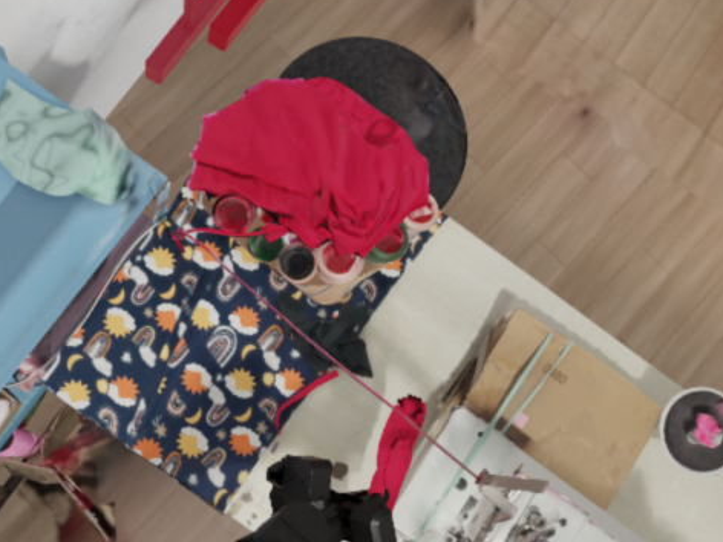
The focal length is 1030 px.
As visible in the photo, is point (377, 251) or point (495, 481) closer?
point (495, 481)

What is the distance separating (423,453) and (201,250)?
42.4cm

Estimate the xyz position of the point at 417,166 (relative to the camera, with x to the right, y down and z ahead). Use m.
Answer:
(0.076, -0.144, 1.416)

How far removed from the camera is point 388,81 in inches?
69.68

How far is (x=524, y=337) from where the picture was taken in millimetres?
1473

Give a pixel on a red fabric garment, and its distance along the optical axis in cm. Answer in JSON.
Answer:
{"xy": [394, 432], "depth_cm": 122.8}

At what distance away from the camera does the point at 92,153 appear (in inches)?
51.61

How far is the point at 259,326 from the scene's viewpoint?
1.48 meters

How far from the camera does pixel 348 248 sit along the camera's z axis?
1379 millimetres

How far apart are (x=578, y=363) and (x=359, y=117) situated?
1.525ft

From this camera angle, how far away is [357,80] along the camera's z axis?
1.76 meters

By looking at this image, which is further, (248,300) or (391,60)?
(391,60)

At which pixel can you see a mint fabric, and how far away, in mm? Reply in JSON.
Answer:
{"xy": [83, 146], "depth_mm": 1311}

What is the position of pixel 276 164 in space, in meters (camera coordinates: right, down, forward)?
(-0.114, -0.143, 1.386)

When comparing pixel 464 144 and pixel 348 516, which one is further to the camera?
pixel 464 144

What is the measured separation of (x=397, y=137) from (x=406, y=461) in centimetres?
44.9

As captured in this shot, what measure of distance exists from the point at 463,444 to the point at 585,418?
7.33 inches

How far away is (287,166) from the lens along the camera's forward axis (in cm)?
138.2

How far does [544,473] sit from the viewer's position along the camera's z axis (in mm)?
1432
